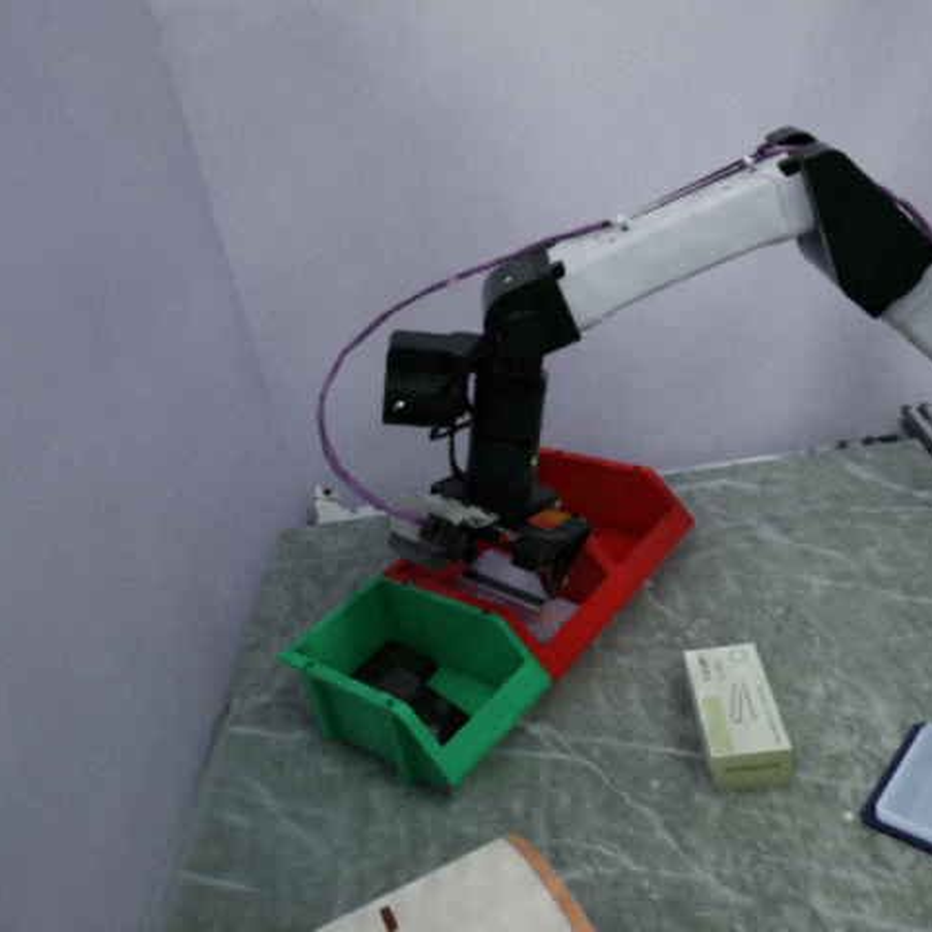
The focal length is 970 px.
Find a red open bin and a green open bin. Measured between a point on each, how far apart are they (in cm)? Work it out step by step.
Red open bin: at (606, 593), depth ≈ 84.9 cm
Green open bin: at (503, 688), depth ≈ 76.1 cm
Offset across the image ≈ 11.5 cm
Depth offset = 84.9 − 76.1 = 8.8 cm
Distance = √(offset across the image² + depth offset²) = √(11.5² + 8.8²) = 14.5 cm
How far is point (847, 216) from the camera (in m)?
0.656
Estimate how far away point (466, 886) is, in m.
0.366
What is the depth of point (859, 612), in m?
0.829
